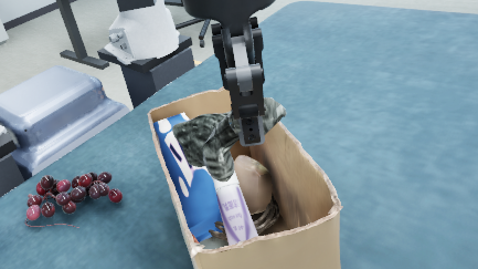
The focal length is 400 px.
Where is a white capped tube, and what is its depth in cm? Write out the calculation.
Pixel: (231, 198)
Opposite edges: (222, 217), (248, 209)
Apparent size = √((248 - 222)² + (217 - 209)²) = 27 px
Physical size ≈ 3.3 cm
Depth = focal length × physical size / apparent size = 400 × 3.3 / 27 = 48.9 cm
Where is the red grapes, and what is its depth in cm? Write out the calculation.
Pixel: (101, 189)
Opposite edges: (27, 206), (111, 179)
Apparent size = √((111 - 27)² + (206 - 179)²) = 88 px
Physical size ≈ 12.5 cm
Depth = focal length × physical size / apparent size = 400 × 12.5 / 88 = 56.8 cm
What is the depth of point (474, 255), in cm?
42.5
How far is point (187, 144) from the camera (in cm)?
40.8
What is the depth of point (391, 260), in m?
0.44
